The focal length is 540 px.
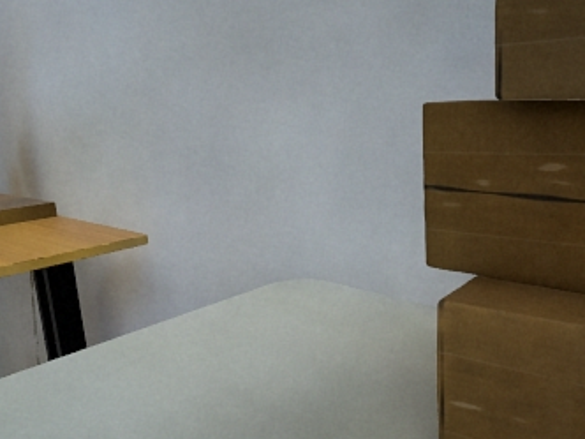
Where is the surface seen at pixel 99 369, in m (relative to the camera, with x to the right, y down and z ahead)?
(-0.147, 0.119, 0.465)

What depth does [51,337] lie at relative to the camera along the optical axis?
4.257 ft

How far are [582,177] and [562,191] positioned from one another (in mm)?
12

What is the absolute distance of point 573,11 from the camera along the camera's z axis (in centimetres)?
21.3

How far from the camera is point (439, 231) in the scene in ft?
1.02

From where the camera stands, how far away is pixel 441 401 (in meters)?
0.28

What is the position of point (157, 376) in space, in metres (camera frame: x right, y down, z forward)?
(-0.099, 0.121, 0.441)

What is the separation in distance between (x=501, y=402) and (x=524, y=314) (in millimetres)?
50

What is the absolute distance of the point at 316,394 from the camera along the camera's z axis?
0.39 m

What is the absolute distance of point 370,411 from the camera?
354mm

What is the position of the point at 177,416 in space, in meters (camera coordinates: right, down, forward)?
(-0.073, 0.131, 0.379)

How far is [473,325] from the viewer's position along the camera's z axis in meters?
0.26

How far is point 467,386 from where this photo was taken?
26.6 cm

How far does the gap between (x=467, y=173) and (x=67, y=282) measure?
797 millimetres

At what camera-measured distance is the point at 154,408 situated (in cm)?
39.4
